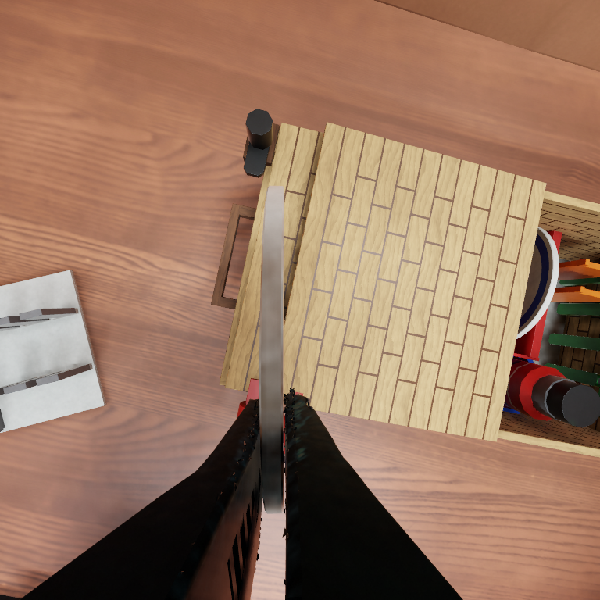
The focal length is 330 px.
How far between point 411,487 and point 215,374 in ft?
0.844

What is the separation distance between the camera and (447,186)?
0.230m

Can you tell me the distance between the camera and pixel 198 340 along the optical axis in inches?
14.39

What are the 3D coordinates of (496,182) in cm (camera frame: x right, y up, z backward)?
(13.8, 8.3, -23.4)

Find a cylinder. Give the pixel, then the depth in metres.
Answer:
(583, 401), 0.254 metres

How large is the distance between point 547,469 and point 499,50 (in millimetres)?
497

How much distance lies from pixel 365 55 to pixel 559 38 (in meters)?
0.217

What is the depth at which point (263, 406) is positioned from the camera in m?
0.071

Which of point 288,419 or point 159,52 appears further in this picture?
point 159,52

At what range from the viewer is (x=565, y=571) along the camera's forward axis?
0.391m

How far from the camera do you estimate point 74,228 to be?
358 mm

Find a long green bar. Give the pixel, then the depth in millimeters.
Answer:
(580, 308), 348 millimeters

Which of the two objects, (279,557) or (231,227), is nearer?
(231,227)

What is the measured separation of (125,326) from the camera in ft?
1.183

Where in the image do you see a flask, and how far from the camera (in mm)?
[528,377], 287 mm

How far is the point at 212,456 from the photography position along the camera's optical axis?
6.4 centimetres

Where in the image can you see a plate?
(272, 405)

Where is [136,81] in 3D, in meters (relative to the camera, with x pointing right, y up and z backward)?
(-0.179, 0.239, -0.364)

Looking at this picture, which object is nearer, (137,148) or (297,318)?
(297,318)

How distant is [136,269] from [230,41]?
27.6 centimetres

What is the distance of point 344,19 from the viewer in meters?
0.380
